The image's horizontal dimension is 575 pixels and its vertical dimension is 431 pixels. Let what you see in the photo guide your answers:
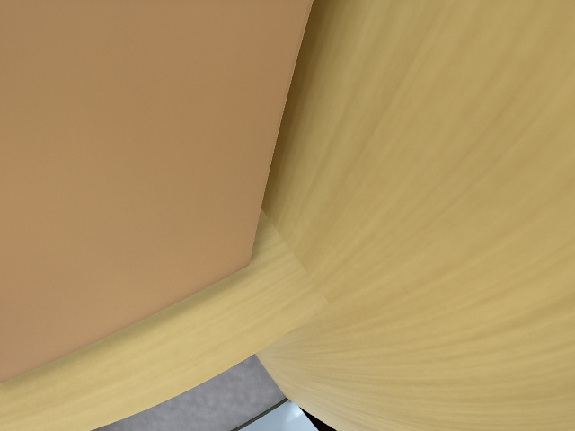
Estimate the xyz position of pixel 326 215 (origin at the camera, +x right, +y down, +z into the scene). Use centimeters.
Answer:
(1.6, 0.0, 10.0)

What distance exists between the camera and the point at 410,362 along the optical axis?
88 millimetres

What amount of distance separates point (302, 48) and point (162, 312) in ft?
0.423

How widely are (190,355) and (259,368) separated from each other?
2.121ft

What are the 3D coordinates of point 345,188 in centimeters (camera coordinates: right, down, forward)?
(2.0, -0.9, 8.4)

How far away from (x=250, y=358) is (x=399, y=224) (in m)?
0.714

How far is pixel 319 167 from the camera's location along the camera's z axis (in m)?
0.091

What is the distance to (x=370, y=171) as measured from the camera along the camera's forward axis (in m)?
0.072

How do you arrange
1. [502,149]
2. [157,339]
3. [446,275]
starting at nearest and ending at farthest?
1. [502,149]
2. [446,275]
3. [157,339]

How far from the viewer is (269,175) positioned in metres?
0.126

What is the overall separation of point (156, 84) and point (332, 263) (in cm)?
9.8

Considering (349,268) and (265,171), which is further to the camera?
(349,268)

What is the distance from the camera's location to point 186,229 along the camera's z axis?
0.065 meters

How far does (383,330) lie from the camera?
9.7 cm

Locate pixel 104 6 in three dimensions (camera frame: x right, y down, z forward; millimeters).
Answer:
(-21, -24, 16)

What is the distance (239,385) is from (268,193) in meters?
0.680

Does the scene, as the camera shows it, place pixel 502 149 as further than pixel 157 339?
No

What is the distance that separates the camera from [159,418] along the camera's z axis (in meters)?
0.474

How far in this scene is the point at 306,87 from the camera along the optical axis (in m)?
0.078

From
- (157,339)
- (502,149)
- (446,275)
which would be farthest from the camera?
(157,339)

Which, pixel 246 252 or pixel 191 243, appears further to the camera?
pixel 246 252

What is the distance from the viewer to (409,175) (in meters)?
0.061
